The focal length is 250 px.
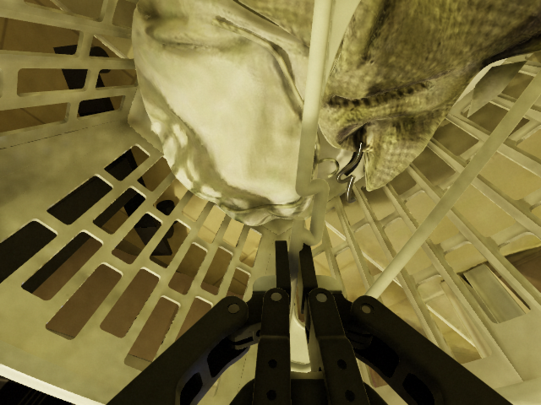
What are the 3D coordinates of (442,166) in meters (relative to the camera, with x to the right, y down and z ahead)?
(0.229, -0.048, 0.337)

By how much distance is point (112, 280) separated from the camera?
891mm

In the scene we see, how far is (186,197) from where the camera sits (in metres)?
0.343

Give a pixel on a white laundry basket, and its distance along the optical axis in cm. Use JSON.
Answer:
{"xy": [46, 149], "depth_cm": 24.3}

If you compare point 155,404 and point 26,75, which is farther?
point 26,75

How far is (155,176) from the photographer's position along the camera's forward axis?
84.5 centimetres

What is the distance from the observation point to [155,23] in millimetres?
219

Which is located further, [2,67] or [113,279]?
[113,279]

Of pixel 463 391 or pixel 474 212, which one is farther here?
pixel 474 212

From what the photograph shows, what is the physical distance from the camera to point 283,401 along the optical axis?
0.076m

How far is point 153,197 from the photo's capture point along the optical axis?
31.1 cm

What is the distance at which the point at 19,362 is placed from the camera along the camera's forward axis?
0.584 ft

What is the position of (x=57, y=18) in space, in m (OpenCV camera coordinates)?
(-0.152, -0.132, 0.181)

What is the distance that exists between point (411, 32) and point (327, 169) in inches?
7.37

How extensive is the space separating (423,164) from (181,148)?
1.032 ft

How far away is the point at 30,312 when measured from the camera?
0.636ft

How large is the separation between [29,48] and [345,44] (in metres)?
0.887

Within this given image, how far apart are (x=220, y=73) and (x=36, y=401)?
0.850 metres
